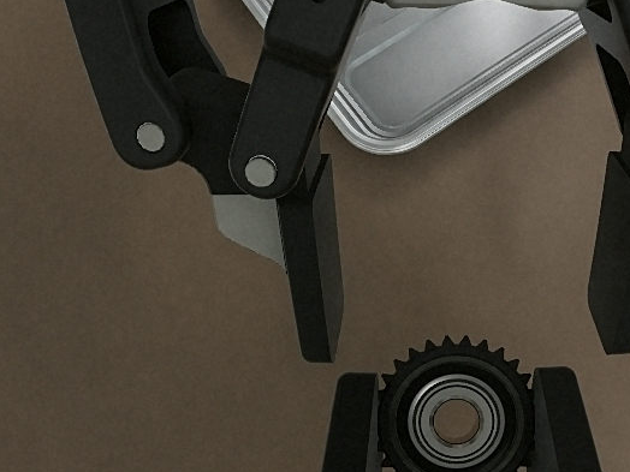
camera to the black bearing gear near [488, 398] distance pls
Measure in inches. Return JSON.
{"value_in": 3.5}

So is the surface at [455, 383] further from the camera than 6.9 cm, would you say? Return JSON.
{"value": true}

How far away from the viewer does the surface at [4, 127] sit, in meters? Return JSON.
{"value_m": 0.245}

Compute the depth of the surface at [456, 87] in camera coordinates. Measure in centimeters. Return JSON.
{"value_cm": 20.6}

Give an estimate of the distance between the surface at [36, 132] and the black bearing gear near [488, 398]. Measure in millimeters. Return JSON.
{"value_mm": 224}

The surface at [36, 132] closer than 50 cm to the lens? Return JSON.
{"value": true}

